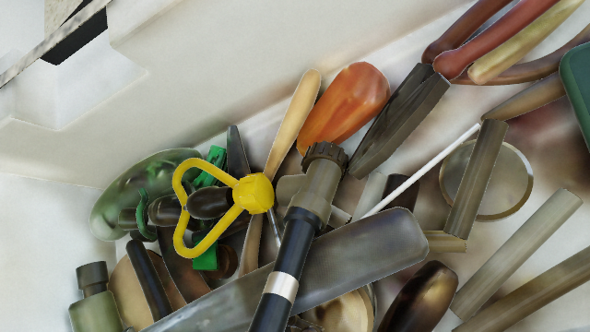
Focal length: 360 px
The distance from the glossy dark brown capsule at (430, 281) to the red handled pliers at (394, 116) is 0.115 metres.
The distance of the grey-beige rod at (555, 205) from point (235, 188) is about 0.209 metres.
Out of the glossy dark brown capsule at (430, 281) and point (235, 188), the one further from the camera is point (235, 188).
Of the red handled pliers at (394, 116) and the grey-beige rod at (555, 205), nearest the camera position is the grey-beige rod.
